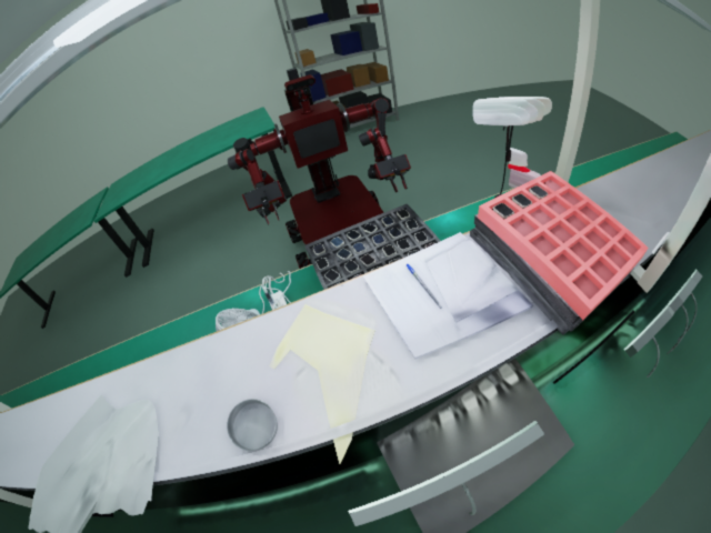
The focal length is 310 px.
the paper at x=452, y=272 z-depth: 0.722 m
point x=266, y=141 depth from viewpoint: 1.519 m
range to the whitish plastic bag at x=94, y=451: 0.506 m
